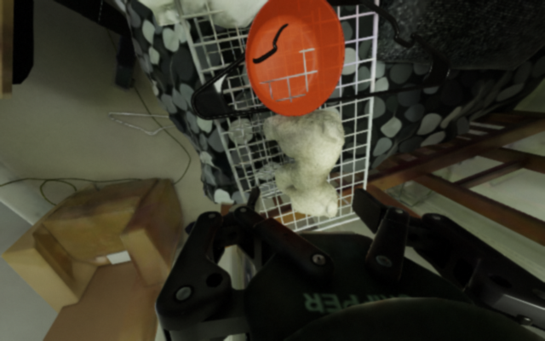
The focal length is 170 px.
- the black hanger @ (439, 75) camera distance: 28.4 centimeters
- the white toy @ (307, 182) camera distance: 23.0 centimeters
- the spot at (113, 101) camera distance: 110.0 centimeters
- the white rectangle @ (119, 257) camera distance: 109.7 centimeters
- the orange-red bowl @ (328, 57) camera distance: 22.0 centimeters
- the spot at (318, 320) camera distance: 3.7 centimeters
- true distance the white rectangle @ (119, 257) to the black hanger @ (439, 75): 167.9 centimeters
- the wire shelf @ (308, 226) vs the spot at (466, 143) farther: the spot at (466, 143)
